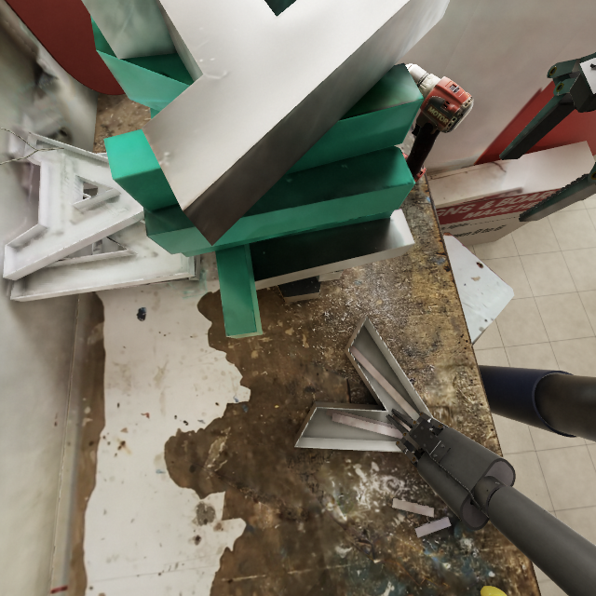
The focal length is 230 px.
Need the closer of the surface at (121, 76) and the surface at (352, 425) to the camera.
The surface at (121, 76).
What's the depth of the short strip at (432, 525) in this frame in centimetres?
44.8 cm.
How far is the surface at (429, 509) from where the picture was taken in centimetres?
45.4 cm.
Let me know the depth of the surface at (144, 340). In centimetres, please.
54.0 cm.
